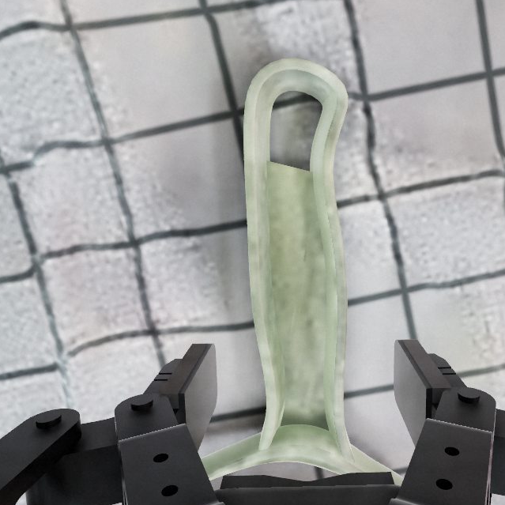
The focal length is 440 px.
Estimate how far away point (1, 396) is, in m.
0.175
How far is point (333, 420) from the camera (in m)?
0.161
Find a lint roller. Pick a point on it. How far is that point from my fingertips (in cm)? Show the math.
Where the fingertips would meet: pixel (305, 371), depth ~ 14.8 cm
Lint roller: pixel (314, 278), depth ~ 16.5 cm
Ahead = object depth - fingertip depth = 16.5 - 14.8 = 1.7 cm
Right of the fingertips ~ 0.3 cm
Down from the fingertips ~ -2.9 cm
Straight-line distance = sqrt(ahead**2 + right**2 + down**2) = sqrt(1.7**2 + 0.3**2 + (-2.9)**2) = 3.4 cm
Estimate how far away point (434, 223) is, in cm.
16.9
